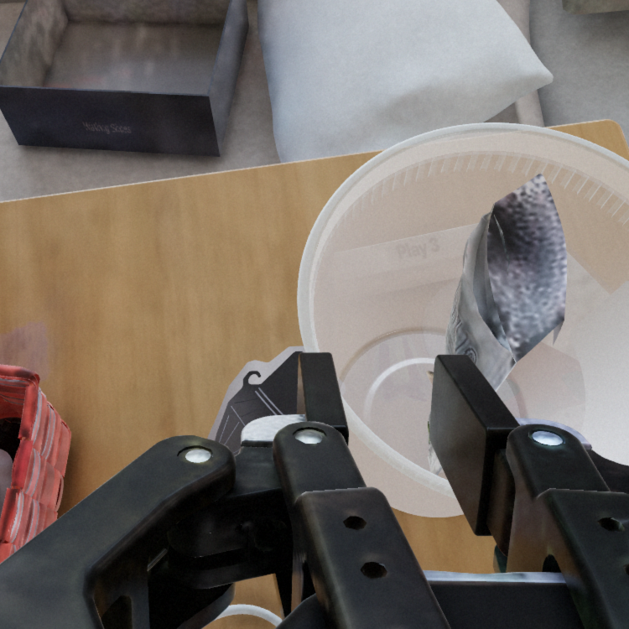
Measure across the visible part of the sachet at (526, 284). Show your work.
Real span: about 2.9 cm
Edge pixels: (462, 270), (565, 293)
Span in pixels = sqrt((565 - 462)^2 + (293 - 270)^2) = 106 px
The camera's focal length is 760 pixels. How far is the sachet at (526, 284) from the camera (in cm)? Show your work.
Distance from the camera = focal length * real span / span in pixels = 760 * 2.9 / 106 = 20.8 cm
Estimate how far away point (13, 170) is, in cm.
110.2
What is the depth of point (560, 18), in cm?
105.9
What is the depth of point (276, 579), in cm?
12.5
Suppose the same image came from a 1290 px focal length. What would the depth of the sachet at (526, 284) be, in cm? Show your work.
Distance from the camera = focal length * real span / span in pixels = 1290 * 2.9 / 106 = 35.3 cm
